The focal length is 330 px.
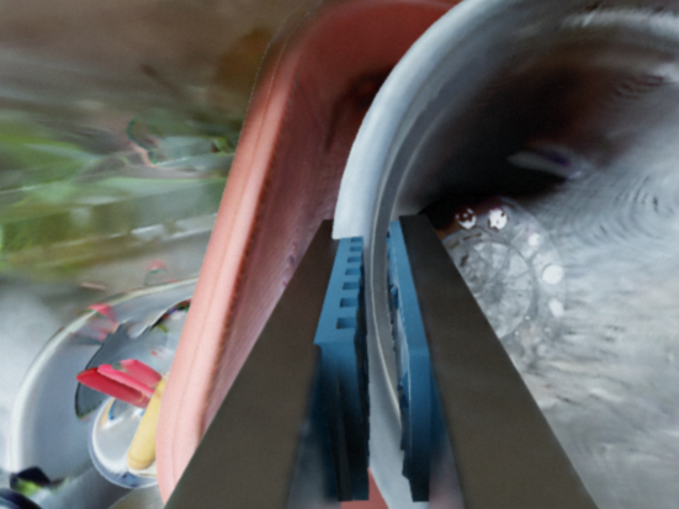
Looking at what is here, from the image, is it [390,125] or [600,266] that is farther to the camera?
[600,266]

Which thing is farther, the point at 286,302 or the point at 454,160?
the point at 454,160

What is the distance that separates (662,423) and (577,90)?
11.5cm

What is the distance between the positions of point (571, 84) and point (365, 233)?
0.314 feet

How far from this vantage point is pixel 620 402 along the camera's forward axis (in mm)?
119

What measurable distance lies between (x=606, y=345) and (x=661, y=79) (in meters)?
0.110

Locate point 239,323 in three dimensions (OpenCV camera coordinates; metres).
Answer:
(-0.033, 0.023, 0.121)

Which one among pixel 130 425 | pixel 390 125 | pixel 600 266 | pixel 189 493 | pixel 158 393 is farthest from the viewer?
pixel 130 425

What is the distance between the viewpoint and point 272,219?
12.7cm

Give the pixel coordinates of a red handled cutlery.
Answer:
(138, 367)

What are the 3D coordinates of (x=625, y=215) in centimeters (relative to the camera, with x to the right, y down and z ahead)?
(12.5, -1.7, 13.0)

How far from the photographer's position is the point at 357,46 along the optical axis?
134mm

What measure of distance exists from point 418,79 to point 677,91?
0.309 ft

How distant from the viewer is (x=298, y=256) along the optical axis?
16.4 cm

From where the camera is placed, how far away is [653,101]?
9.4cm

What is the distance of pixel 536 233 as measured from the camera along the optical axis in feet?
0.573

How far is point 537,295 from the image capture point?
6.77 inches

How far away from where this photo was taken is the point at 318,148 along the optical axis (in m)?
0.161
